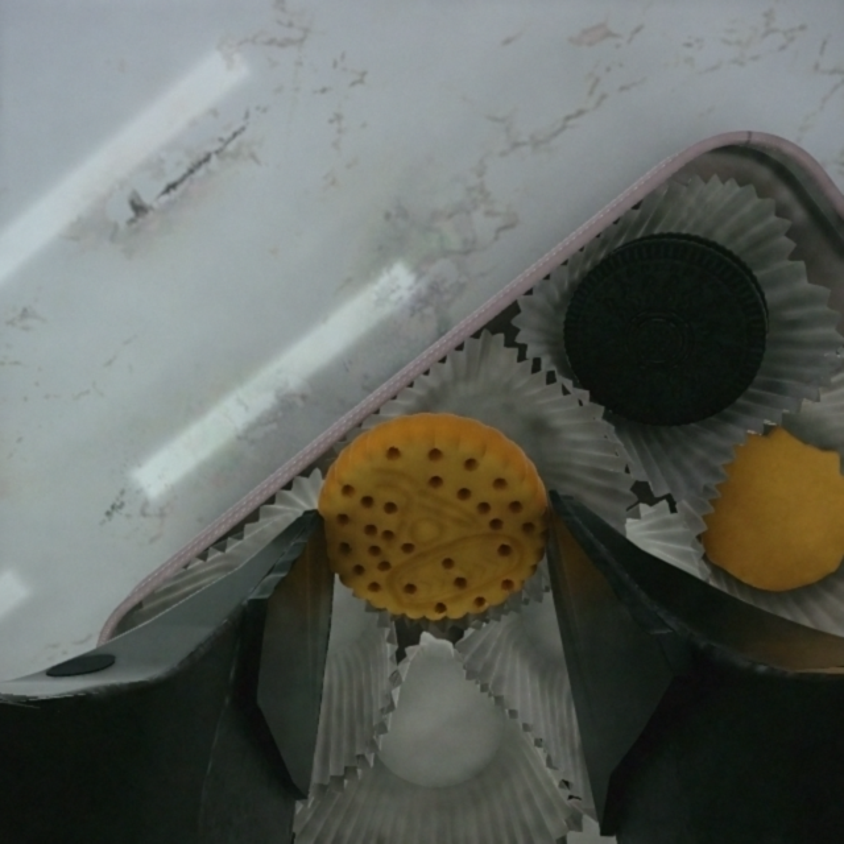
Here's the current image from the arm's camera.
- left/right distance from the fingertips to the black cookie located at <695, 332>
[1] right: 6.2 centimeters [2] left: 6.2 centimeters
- 1
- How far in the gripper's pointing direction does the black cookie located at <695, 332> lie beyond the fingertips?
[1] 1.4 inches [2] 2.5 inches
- 1
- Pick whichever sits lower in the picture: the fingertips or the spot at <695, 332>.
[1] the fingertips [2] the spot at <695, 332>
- 1
